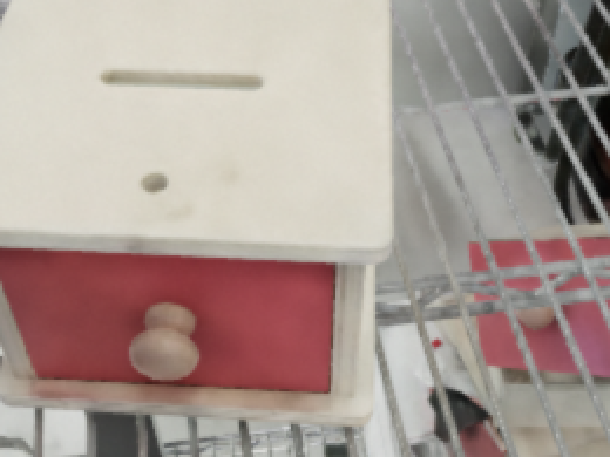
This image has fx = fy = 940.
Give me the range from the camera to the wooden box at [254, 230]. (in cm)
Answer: It's about 28.9cm away.
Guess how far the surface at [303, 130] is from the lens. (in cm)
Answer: It's about 31.9cm away.
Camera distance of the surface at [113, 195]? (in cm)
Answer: 29.8cm.
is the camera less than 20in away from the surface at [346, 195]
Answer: Yes.
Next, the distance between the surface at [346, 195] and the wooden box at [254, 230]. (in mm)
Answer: Best guess: 32mm.
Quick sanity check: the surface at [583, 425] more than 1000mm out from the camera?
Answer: No.
